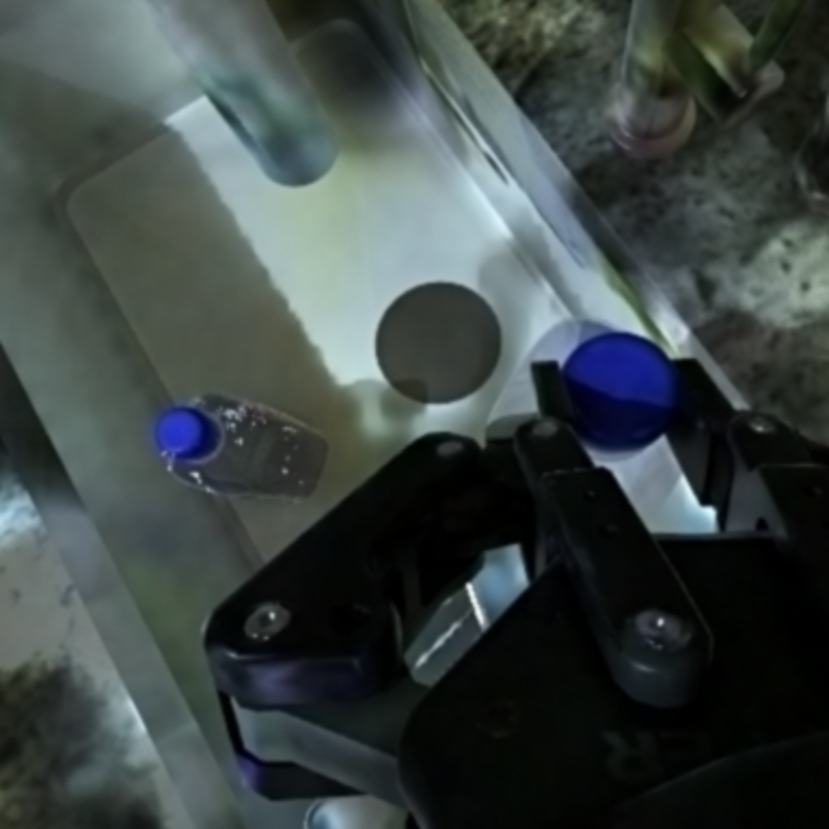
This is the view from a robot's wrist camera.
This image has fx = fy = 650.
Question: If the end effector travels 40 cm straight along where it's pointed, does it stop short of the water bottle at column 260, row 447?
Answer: No.

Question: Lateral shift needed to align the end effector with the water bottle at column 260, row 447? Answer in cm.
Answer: left 18

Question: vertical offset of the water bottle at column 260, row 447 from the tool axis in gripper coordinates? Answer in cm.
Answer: down 13

